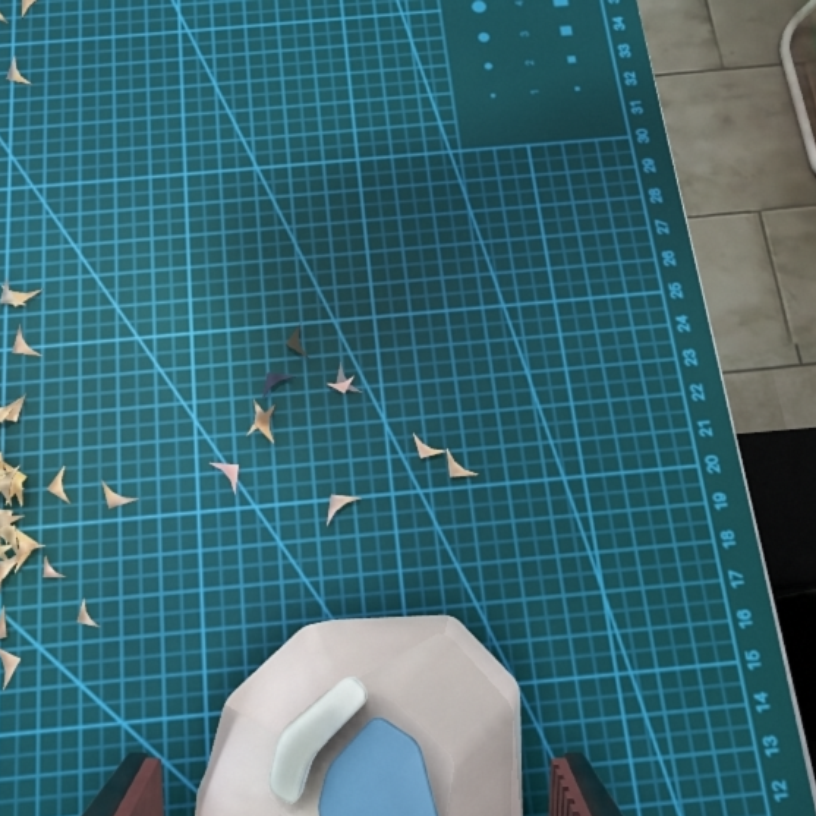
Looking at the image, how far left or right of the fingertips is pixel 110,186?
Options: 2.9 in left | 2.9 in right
2.9 in left
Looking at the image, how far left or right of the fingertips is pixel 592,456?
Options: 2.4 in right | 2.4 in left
2.4 in right
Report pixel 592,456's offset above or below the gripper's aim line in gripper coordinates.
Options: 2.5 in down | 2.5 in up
2.5 in up
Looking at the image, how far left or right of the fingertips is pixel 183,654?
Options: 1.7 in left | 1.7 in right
1.7 in left
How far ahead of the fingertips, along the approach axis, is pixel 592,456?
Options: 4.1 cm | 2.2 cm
4.1 cm
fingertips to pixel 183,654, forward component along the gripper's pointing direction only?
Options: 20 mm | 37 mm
20 mm
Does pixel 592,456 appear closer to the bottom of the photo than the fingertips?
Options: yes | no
no
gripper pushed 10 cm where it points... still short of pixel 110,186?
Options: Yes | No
No
